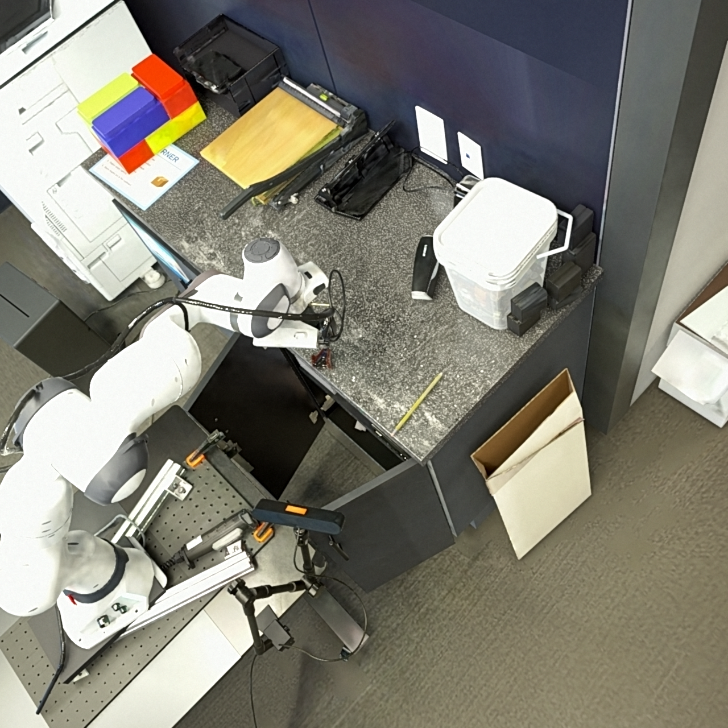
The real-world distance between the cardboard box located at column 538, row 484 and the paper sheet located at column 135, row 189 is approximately 4.6 feet.
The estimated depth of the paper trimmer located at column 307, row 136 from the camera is 6.6 feet.
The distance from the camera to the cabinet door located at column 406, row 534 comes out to 6.4 feet.
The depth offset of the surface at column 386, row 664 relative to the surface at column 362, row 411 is 1.8 feet.
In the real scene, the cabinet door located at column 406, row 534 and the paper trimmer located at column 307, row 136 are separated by 3.6 feet, point to point.
